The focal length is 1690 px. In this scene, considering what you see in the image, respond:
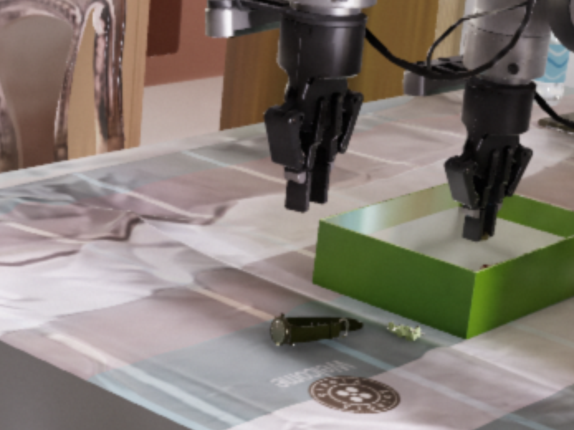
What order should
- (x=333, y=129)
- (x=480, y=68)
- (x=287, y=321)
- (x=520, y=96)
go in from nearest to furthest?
(x=480, y=68), (x=333, y=129), (x=287, y=321), (x=520, y=96)

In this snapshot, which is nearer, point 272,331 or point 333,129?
point 333,129

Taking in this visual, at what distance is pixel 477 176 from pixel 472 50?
14.2cm

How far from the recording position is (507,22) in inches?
68.84

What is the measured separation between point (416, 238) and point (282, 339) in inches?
14.70

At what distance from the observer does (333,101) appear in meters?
1.51

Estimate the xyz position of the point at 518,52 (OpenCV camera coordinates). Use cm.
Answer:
(24.0, -16.9, 175.5)

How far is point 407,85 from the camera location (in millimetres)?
1818

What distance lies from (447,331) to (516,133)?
0.756 ft

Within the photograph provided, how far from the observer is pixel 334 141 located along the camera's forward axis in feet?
5.04

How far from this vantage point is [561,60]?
273.2 centimetres

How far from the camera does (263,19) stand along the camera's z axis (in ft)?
5.01

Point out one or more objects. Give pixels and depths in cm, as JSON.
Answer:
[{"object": "green open box", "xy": [548, 250], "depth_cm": 179.9}, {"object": "black strap watch", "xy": [296, 331], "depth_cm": 164.3}]

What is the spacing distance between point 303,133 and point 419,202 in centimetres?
48.0

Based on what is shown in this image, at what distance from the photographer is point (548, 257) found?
180.4cm

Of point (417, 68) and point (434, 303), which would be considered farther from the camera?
point (434, 303)

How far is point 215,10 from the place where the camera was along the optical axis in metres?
1.48

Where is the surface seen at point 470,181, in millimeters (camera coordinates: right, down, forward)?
(195, -36, 1797)
